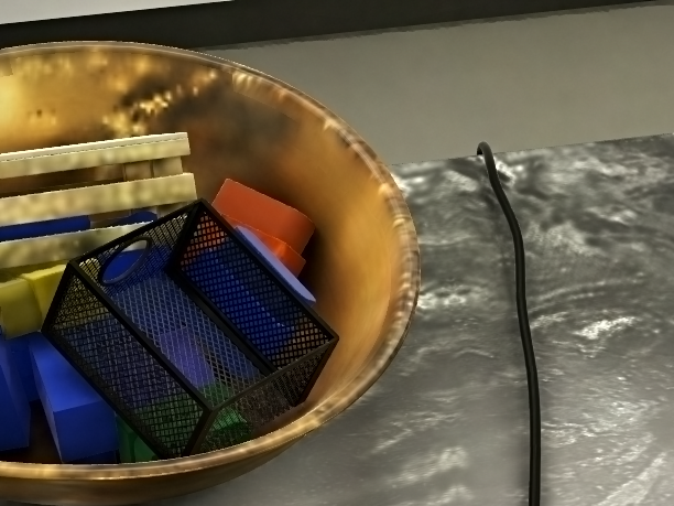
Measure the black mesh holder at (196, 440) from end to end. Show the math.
Actual size ≈ 12.7 cm
Endpoints: (104, 244), (270, 420)
Size in pixels = √((270 - 104)² + (420 - 244)²) = 242 px
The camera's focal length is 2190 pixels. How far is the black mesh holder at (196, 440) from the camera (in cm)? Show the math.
Distance = focal length · actual size / size in pixels = 2190 · 12.7 / 242 = 114.9 cm
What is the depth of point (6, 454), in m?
1.193
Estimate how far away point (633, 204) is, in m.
1.368
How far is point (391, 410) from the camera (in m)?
1.234
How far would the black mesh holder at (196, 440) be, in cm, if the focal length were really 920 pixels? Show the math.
Distance = focal length · actual size / size in pixels = 920 · 12.7 / 242 = 48.3 cm
